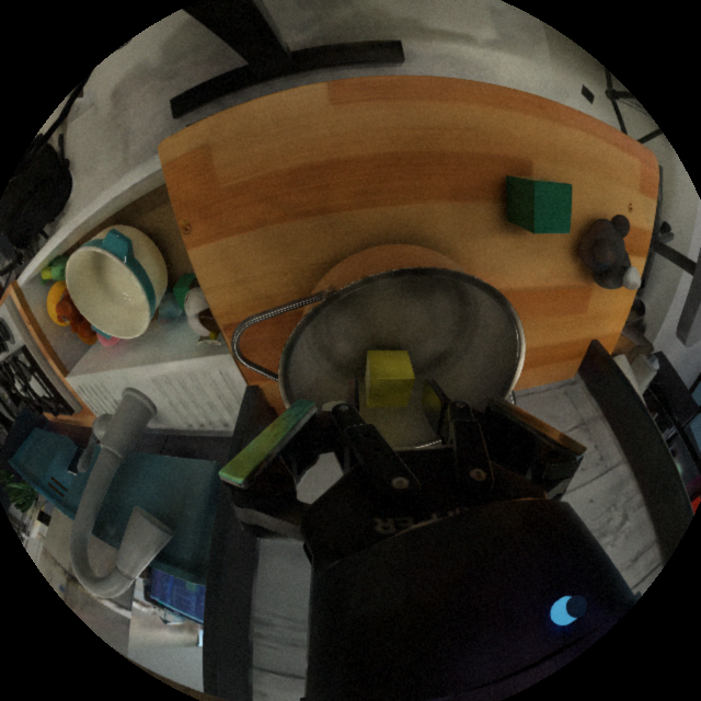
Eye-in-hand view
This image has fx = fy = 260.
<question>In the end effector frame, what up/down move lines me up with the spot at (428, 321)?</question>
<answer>1.7 in up.</answer>
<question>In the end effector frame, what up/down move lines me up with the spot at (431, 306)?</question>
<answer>2.1 in up.</answer>
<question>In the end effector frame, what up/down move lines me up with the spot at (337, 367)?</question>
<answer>0.2 in up.</answer>
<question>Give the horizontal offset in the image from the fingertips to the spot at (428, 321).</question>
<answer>1.1 in to the right.</answer>
